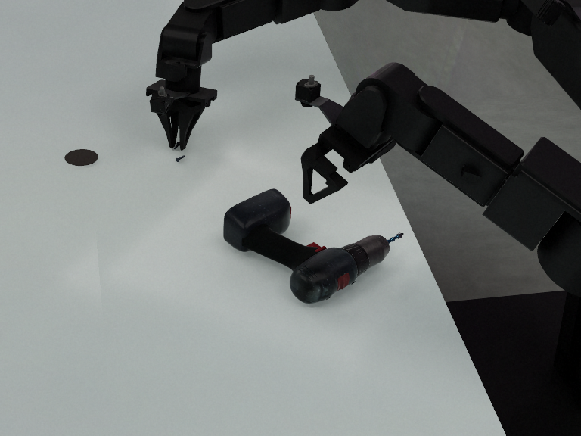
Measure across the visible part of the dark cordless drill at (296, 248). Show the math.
Actual span: about 21.9 cm
Edges: (223, 223), (364, 271)
Apparent span = sqrt((364 - 223)^2 + (271 - 223)^2) = 149 px
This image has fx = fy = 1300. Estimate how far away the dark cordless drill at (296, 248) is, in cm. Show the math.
Distance from the camera = focal length * actual span / apparent span = 1300 * 21.9 / 149 = 191.1 cm
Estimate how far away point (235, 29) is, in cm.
213.3
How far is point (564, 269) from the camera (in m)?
1.57
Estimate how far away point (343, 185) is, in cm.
166.3
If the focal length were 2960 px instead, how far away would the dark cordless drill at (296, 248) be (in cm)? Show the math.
Distance from the camera = focal length * actual span / apparent span = 2960 * 21.9 / 149 = 435.1 cm
